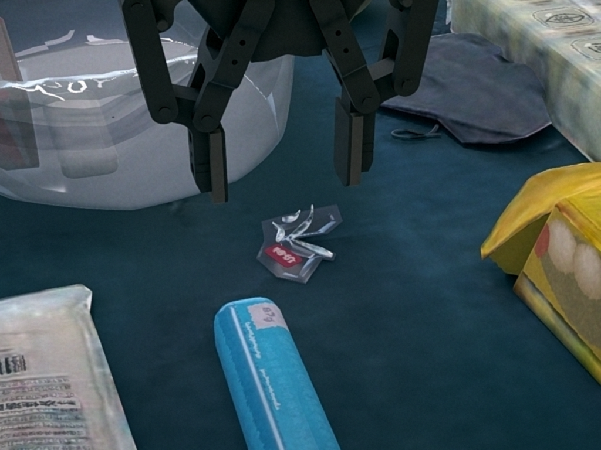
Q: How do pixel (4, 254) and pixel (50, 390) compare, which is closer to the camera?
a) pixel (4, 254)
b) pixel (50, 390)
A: b
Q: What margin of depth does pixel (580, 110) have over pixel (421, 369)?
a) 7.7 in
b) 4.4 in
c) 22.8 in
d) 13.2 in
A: a
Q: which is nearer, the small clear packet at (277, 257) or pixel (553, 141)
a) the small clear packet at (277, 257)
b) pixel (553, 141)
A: a
